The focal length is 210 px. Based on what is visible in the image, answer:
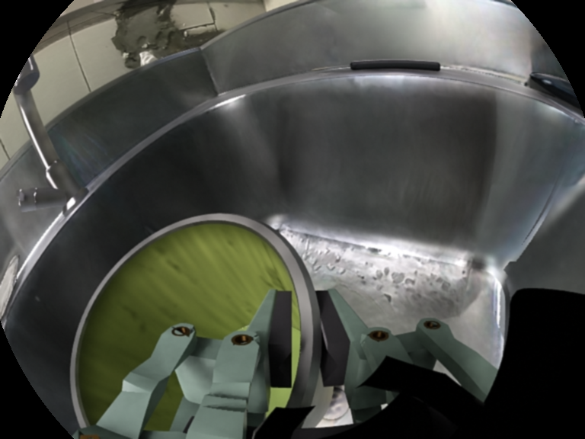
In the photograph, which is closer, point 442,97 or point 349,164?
point 442,97

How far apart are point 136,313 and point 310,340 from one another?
18.4 cm

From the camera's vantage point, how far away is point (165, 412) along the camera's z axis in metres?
0.114

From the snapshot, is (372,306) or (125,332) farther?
(372,306)

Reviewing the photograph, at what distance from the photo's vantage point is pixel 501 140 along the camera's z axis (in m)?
0.137

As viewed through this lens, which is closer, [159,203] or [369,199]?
[159,203]

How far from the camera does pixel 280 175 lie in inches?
13.56

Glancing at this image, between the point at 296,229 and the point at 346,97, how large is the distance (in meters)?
0.252

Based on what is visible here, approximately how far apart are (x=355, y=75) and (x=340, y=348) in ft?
0.789

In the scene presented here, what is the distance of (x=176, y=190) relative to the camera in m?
0.270

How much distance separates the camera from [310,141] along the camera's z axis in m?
0.272

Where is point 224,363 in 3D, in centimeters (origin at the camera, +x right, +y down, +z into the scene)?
(-1.6, 3.4, 4.1)

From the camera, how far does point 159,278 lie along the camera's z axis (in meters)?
0.173

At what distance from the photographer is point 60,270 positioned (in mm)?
133

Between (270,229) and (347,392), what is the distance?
0.093 meters

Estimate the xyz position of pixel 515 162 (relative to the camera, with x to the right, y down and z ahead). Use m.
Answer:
(0.250, -0.064, 0.138)

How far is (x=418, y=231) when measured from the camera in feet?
0.918

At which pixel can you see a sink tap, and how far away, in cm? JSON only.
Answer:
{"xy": [65, 182], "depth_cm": 14.6}
